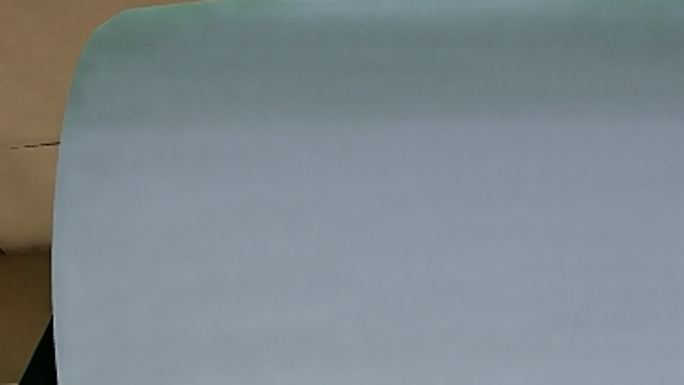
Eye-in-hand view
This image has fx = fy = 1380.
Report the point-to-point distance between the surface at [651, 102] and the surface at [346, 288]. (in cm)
I'd say 2.9cm.
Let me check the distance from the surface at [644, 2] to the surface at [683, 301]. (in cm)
approx 2.9cm
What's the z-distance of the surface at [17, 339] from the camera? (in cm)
Roughly 53.2cm.
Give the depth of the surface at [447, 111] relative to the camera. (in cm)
Approximately 11.2cm.
